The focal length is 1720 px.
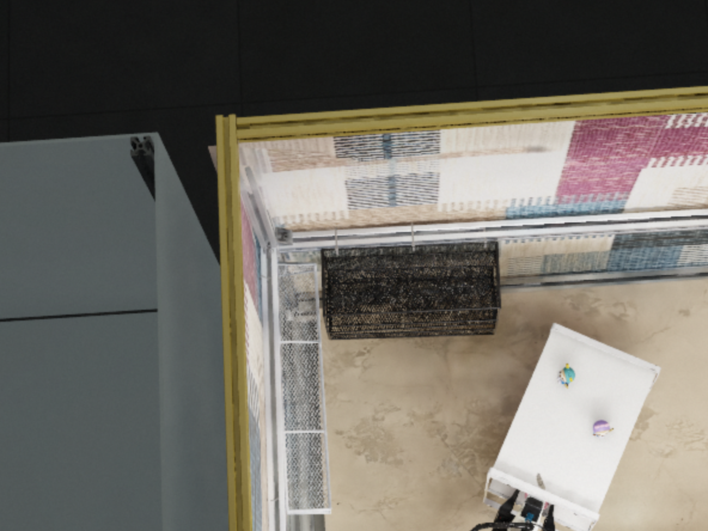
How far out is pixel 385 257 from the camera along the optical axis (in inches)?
124.26

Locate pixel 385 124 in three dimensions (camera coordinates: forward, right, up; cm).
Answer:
(251.0, 4.6, 20.5)

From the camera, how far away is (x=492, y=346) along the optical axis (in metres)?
3.41

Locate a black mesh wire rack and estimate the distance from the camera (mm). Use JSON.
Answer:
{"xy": [325, 279], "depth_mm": 3119}

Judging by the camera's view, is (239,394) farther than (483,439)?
No

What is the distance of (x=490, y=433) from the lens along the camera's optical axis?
335.9cm

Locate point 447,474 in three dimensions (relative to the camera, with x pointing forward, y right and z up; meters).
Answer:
(3.341, 0.182, -0.405)

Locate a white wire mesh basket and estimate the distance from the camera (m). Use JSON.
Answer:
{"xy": [319, 340], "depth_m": 3.034}

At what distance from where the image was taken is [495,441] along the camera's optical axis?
3.35 metres

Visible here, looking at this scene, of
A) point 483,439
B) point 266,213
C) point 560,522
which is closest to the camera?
point 266,213

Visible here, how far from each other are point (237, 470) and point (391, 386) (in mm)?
1032

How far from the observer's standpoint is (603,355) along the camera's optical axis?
304.9 cm

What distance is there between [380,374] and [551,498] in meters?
0.56

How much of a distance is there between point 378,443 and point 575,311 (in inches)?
18.57

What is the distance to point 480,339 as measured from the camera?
134.31 inches

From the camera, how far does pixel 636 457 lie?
3.33m

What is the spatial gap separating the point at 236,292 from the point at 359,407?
983 mm

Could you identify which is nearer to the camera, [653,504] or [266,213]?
[266,213]

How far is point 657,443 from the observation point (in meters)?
3.34
